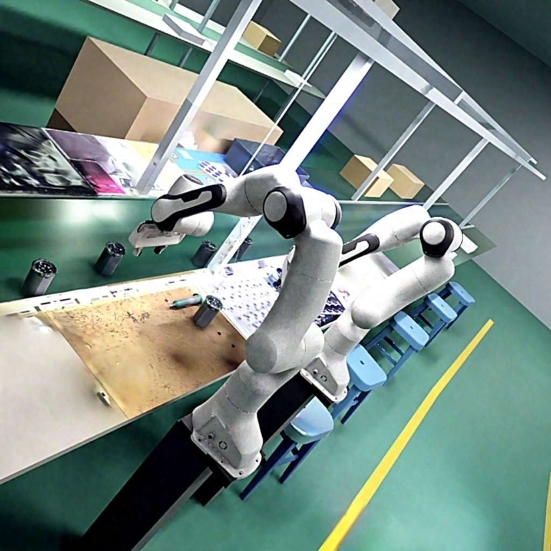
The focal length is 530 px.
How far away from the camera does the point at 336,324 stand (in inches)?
72.81

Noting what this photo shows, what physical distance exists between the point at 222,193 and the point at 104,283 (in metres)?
0.574

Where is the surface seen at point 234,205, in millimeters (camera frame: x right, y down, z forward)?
(-102, -174, 1337)

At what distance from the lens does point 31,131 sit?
6.704ft

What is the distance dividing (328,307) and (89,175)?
113.5 centimetres

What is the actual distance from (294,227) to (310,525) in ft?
5.964

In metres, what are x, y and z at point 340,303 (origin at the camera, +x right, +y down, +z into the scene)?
(0.306, 0.131, 2.523)

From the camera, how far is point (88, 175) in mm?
2055

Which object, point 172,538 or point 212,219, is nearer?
point 212,219

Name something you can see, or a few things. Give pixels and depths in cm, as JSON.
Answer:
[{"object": "black bag", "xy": [21, 158], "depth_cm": 186.5}, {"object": "dark grey cylinder", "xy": [112, 254], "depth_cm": 165.1}, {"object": "blue stool", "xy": [310, 424], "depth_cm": 228.6}, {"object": "pink packet", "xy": [94, 175], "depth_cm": 208.0}]

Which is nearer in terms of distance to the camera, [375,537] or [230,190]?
[230,190]

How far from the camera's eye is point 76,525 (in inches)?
72.50

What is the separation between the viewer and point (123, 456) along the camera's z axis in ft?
7.084

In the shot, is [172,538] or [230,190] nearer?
[230,190]

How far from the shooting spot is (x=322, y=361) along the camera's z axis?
6.112ft

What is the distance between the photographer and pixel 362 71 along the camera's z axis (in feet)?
5.569

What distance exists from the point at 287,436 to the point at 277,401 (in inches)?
13.70

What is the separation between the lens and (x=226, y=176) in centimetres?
295.3
